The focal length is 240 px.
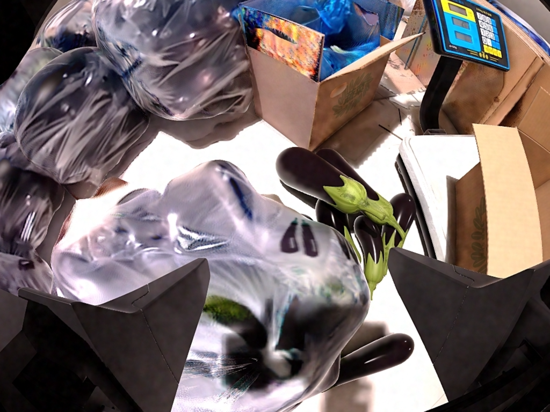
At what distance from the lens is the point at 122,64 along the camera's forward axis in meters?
0.369

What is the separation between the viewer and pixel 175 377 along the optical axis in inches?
2.56

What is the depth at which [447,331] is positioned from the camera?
6.0 cm

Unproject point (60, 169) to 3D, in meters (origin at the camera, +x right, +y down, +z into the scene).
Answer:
(-0.512, -0.087, 0.413)

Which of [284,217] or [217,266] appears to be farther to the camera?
[284,217]

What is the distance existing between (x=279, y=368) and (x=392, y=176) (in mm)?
493

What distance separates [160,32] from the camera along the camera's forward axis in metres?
0.298

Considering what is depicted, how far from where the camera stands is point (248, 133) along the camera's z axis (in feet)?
1.910

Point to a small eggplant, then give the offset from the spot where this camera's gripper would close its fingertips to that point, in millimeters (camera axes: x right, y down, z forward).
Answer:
(369, 237), offset (165, 31, 319)

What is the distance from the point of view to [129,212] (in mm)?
344

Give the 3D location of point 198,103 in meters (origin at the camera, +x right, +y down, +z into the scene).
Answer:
(-0.155, -0.208, 0.445)

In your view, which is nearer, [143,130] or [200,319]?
[200,319]

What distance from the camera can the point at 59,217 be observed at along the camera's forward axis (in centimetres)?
50.6

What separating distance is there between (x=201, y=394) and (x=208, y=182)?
26.5 centimetres

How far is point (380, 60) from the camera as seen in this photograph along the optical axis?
1.484 feet

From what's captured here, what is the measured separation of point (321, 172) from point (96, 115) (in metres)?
0.487

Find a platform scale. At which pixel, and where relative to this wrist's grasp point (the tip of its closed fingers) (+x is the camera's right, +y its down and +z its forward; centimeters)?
(468, 27), offset (36.3, -37.4, 16.1)

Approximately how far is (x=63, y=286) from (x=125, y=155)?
0.422 m

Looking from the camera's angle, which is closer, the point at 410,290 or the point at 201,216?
the point at 410,290
